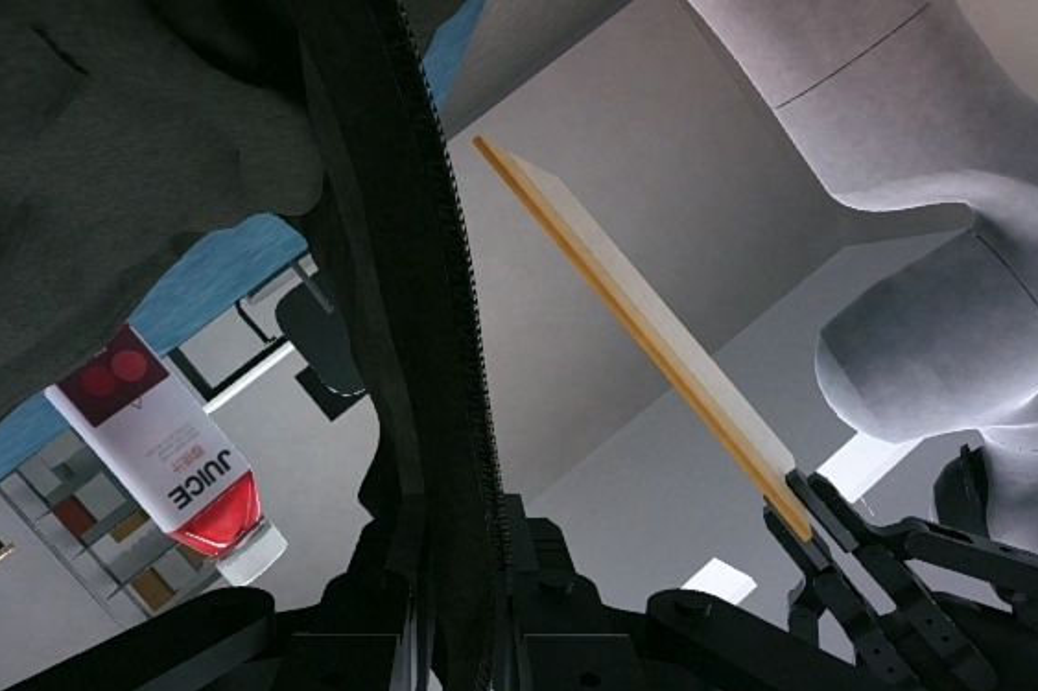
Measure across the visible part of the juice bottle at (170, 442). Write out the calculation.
Real size ≈ 6.3 cm
Opposite edges: (123, 484), (206, 412)
Size in the image = √((206 − 123)² + (484 − 412)²) = 110 px
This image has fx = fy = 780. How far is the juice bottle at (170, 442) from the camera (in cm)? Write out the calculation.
Distance = focal length × real size / size in the image = 780 × 6.3 / 110 = 44.7 cm
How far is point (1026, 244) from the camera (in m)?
0.454
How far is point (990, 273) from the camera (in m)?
0.465
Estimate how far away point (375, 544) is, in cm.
13.7
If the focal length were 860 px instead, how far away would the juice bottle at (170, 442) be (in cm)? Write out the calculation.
Distance = focal length × real size / size in the image = 860 × 6.3 / 110 = 49.3 cm
